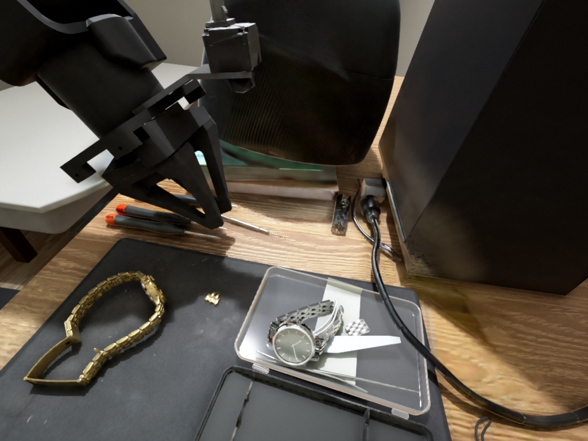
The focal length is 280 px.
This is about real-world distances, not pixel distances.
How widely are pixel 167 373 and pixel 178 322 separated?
34 mm

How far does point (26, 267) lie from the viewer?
1.13 metres

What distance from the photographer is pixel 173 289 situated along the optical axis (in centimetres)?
21.8

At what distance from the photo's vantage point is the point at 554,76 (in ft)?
0.49

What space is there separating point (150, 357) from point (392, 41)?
12.57 inches

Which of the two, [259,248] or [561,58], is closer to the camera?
[561,58]

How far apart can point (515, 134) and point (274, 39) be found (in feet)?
0.62

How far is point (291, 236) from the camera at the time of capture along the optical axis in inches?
10.96

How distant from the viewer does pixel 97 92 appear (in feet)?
0.54

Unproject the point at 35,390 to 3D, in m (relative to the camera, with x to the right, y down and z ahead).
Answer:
(-0.149, 0.098, 0.161)

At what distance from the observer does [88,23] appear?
5.95 inches

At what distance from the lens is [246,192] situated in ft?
1.06

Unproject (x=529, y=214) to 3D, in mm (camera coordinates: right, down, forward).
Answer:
(171, -4, 203)

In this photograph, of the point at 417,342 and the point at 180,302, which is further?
the point at 180,302

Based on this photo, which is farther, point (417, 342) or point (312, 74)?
point (312, 74)

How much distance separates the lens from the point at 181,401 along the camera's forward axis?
6.40 inches

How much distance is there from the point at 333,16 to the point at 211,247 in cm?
22.2
